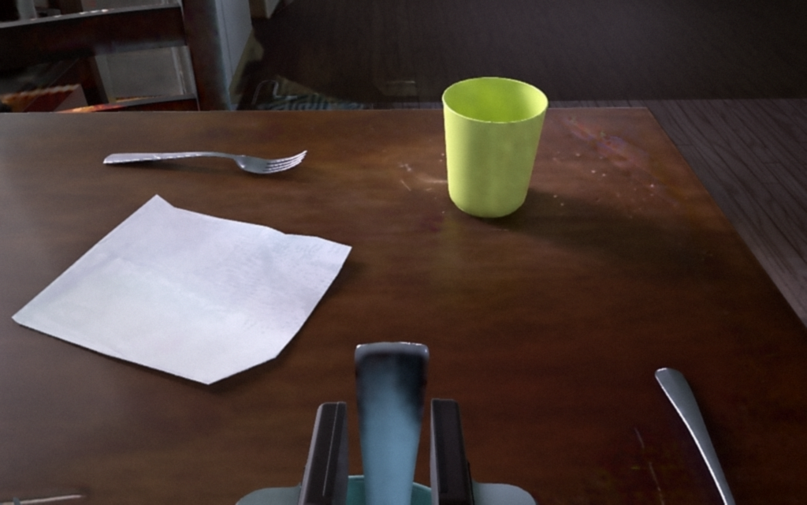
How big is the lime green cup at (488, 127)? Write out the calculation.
Actual size ≈ 10.6 cm
Opposite edges: (468, 213), (500, 78)
Size in the image = √((500 - 468)² + (213 - 78)²) = 139 px
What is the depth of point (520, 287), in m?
0.473
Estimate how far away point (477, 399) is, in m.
0.394
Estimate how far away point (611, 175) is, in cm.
59.2
